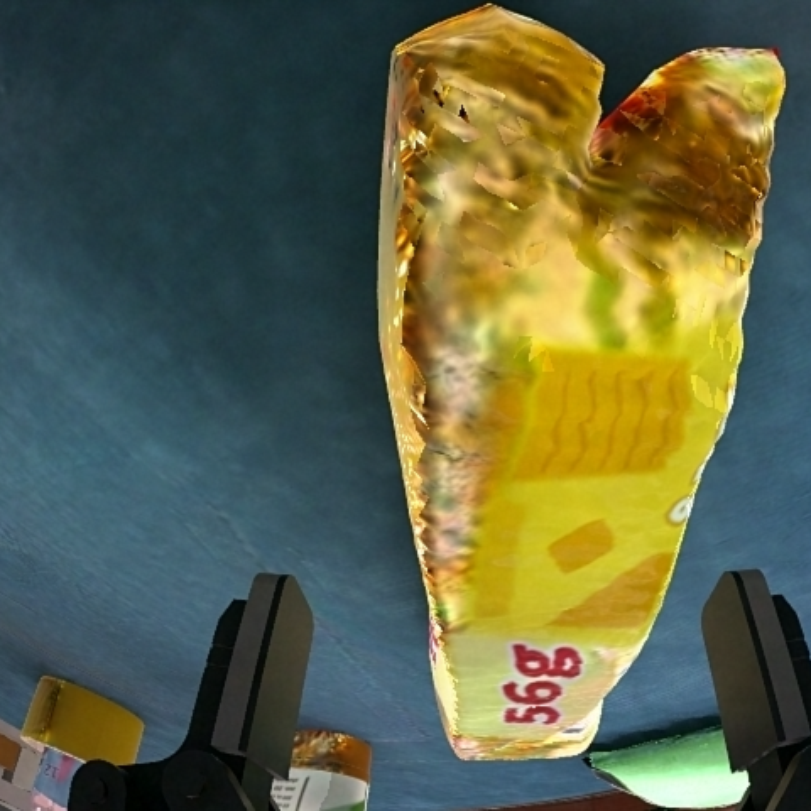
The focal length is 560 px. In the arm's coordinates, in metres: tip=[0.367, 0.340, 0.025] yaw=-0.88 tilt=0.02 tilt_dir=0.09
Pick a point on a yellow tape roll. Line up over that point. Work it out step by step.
Yellow tape roll: pixel (87, 713)
Spot straight below the gripper: (505, 455)
Gap right in the picture: about -0.285 m
Gap up in the picture: about -0.243 m
Picture right, in the arm's axes = (cos(yaw), sin(yaw)) = (cos(-0.88), sin(-0.88)) = (0.637, -0.771)
Picture up, in the arm's axes = (-sin(yaw), cos(yaw)) = (0.771, 0.637)
Move = gap right * picture right + gap up * picture up = -0.285 * (0.637, -0.771) + (-0.243) * (0.771, 0.637) = (-0.369, 0.065) m
New position = tip + move = (0.367, 0.340) + (-0.369, 0.065) = (-0.002, 0.405) m
Distance to move = sqrt((-0.369)^2 + 0.065^2) = 0.375 m
Lined up before moving (within 0.02 m)? 0.375 >= 0.02, so no
